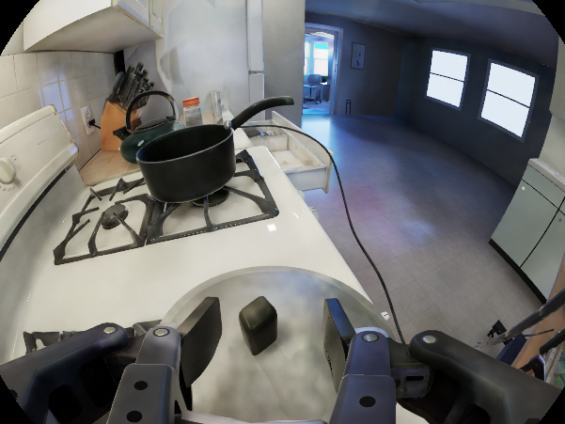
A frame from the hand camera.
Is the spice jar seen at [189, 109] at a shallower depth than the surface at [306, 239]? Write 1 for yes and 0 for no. 0
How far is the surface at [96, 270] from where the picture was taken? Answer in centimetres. 26.5 centimetres
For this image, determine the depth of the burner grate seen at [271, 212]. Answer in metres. 0.364 metres
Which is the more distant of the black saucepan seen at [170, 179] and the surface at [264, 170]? the surface at [264, 170]
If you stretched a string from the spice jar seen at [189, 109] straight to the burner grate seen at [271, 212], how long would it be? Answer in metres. 0.373 metres
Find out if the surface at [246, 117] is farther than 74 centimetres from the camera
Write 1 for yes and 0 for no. 0
